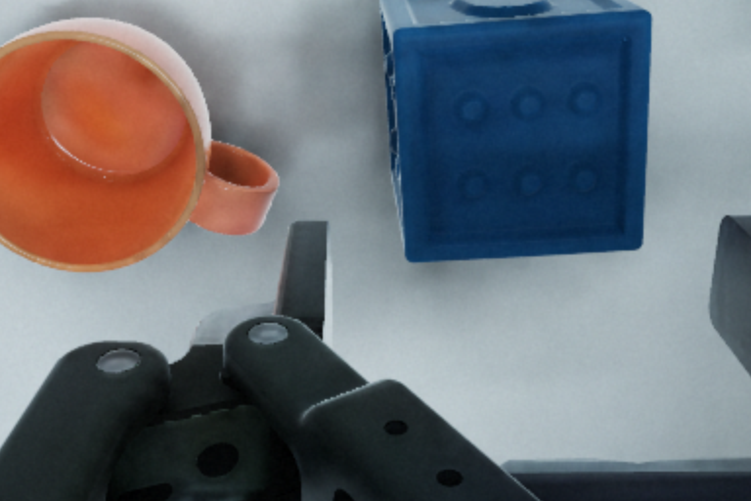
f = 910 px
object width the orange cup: 0.06 m
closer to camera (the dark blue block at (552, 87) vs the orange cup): The dark blue block
